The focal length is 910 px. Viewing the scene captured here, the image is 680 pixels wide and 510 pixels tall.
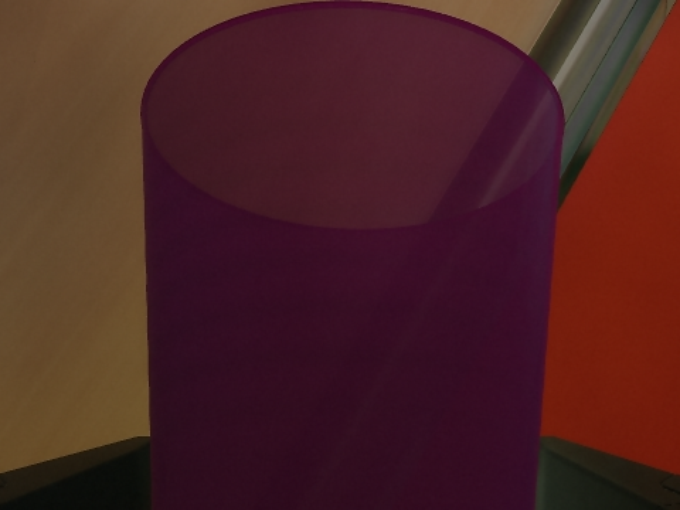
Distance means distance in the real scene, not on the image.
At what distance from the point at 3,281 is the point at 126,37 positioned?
11.6cm

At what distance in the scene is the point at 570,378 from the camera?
0.725 meters

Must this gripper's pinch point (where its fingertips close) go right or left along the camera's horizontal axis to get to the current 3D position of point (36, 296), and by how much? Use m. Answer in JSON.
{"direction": "left", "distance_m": 0.138}

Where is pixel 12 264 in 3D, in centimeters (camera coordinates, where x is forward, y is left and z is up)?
(39.2, 13.9, -0.4)

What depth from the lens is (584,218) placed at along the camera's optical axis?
0.785 m

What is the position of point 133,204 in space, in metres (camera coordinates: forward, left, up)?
(0.442, 0.099, 0.024)

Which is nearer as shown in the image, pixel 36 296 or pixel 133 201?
pixel 36 296

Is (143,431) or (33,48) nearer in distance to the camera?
(33,48)

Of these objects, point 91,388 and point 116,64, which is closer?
point 116,64

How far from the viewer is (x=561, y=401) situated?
0.719m

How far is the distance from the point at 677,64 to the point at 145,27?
588mm

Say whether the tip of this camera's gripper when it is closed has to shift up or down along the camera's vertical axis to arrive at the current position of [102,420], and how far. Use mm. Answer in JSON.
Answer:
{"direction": "down", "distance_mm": 54}

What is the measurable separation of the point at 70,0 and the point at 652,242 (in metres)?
0.547

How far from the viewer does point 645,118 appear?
813 mm

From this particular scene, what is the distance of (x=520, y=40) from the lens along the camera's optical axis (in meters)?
0.775

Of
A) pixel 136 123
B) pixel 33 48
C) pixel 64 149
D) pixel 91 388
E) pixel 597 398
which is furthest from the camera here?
pixel 597 398

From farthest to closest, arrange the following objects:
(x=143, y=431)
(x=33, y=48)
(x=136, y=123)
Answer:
(x=143, y=431) → (x=136, y=123) → (x=33, y=48)

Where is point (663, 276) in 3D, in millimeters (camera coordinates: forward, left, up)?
(742, -268, -18)

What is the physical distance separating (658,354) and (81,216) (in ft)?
1.591

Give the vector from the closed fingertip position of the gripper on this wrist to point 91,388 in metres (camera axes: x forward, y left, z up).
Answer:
(0.317, 0.129, -0.034)

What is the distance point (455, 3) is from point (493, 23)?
0.079 metres

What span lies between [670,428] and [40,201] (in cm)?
50.6

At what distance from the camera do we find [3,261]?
0.388 meters

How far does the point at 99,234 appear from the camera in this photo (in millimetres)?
430

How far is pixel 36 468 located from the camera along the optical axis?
0.122 m

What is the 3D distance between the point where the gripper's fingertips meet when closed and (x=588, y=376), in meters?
0.606

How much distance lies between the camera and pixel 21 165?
0.376 metres
